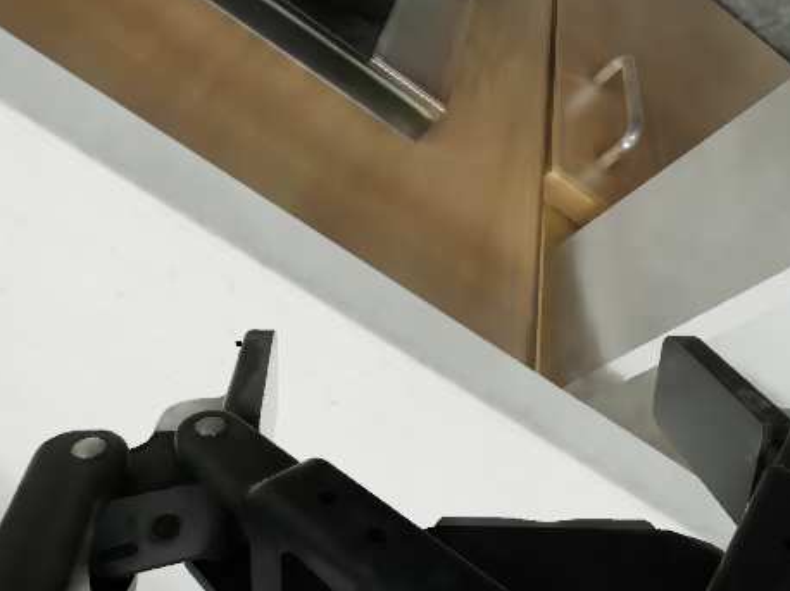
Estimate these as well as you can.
The side of the gripper that the surface at (185, 397) is on is the left.
Looking down the gripper's axis, the fingertips are behind the surface at (185, 397) by 97 millimeters.
Seen from the hand camera, aiming at the surface at (185, 397) calls for a shift down.
Lining up the fingers on the surface at (702, 531) means moving them 110 millimeters to the right and 108 millimeters down.
The forward distance from the fingertips along the gripper's axis to the surface at (702, 531) is 65 millimeters.
